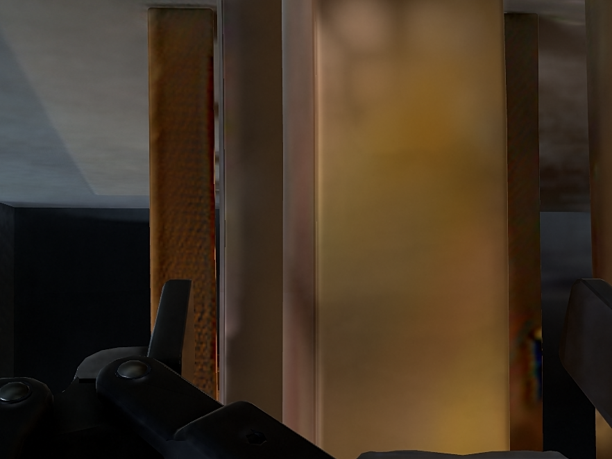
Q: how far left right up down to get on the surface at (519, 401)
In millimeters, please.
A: right by 173 mm and down by 228 mm
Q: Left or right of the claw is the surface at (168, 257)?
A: left
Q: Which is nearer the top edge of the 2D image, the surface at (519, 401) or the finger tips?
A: the finger tips
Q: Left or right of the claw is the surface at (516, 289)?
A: right
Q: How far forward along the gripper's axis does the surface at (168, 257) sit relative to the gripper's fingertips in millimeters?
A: approx. 315 mm
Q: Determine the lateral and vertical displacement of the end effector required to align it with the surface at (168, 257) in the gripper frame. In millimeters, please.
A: left by 88 mm and down by 124 mm
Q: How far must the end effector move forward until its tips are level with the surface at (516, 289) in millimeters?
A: approx. 316 mm
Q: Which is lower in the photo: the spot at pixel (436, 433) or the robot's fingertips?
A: the spot at pixel (436, 433)
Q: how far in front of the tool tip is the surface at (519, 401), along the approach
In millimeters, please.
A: approx. 280 mm
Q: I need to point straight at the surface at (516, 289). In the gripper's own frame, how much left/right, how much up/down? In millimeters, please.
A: right by 173 mm and down by 152 mm
